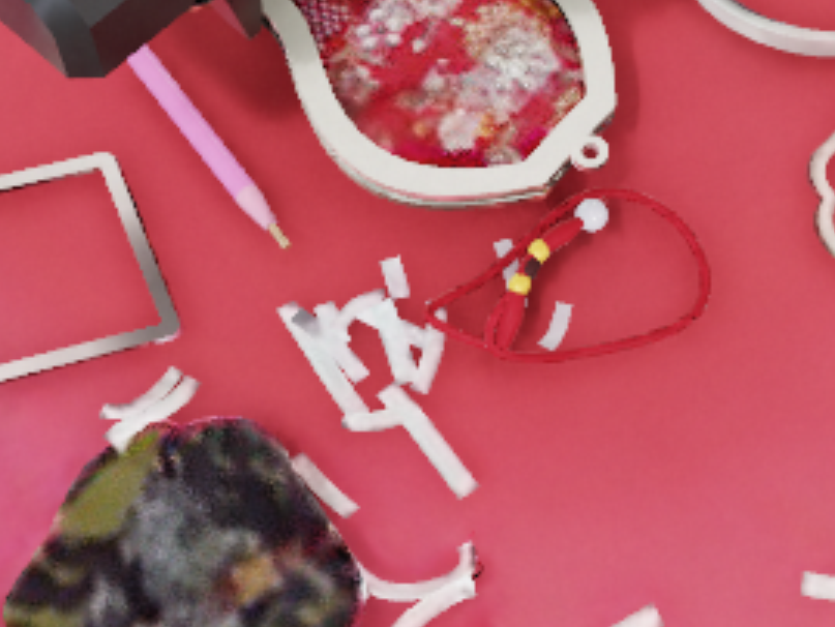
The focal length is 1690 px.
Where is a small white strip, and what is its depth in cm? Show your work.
Position in the image: (420, 429)
Edge pixels: (387, 388), (471, 492)
Apparent size = √((471 - 387)² + (492 - 388)²) = 134 px
Actual size ≈ 3.4 cm
Distance from the camera = focal length × actual size / apparent size = 1690 × 3.4 / 134 = 42.9 cm
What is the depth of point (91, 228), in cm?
45.1
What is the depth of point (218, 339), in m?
0.43
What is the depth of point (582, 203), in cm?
43.3
